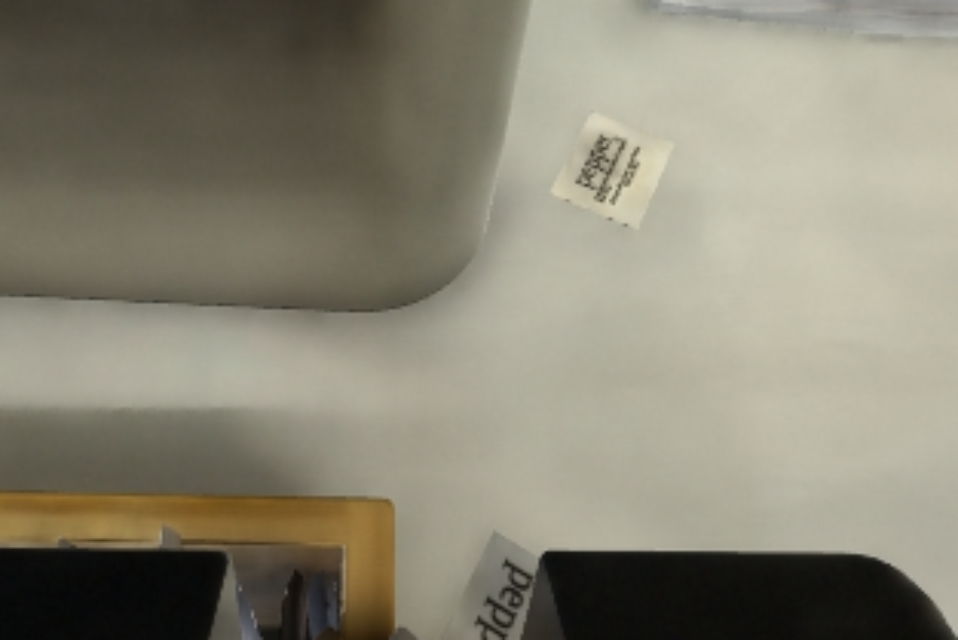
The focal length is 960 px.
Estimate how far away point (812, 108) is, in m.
0.30
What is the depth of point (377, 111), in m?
0.19
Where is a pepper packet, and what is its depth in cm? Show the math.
Pixel: (607, 169)
Endpoints: (572, 151), (654, 186)
Span in pixels = √((654 - 572)² + (186 - 151)²) = 89 px
True span ≈ 2.6 cm
Distance = focal length × true span / span in pixels = 960 × 2.6 / 89 = 28.0 cm
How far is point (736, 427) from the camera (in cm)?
23.5
